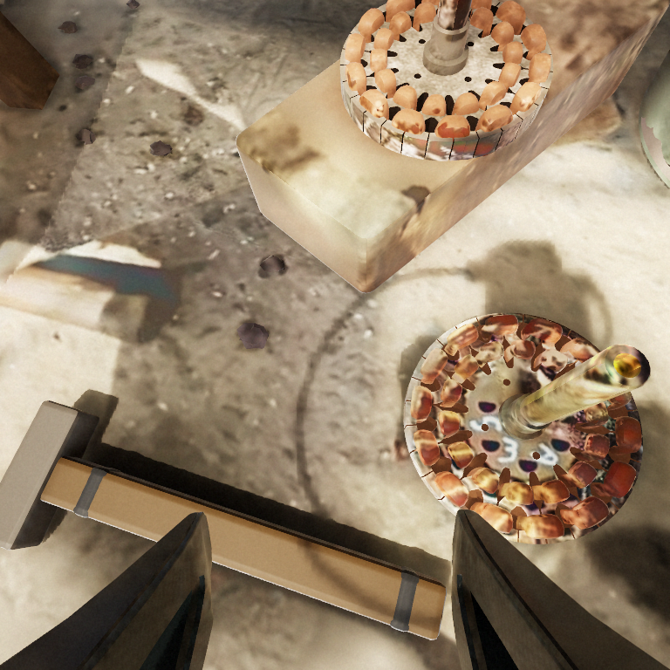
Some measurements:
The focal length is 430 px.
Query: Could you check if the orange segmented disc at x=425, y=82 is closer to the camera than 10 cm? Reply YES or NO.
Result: NO
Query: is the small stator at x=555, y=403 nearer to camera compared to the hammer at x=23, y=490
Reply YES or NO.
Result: YES
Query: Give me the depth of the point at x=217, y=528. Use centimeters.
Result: It's about 23.5 cm away.
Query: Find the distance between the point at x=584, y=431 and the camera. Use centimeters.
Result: The depth is 25.9 cm.
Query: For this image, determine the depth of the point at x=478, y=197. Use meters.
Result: Roughly 0.304 m.
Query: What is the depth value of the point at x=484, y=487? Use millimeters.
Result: It's 235 mm away.
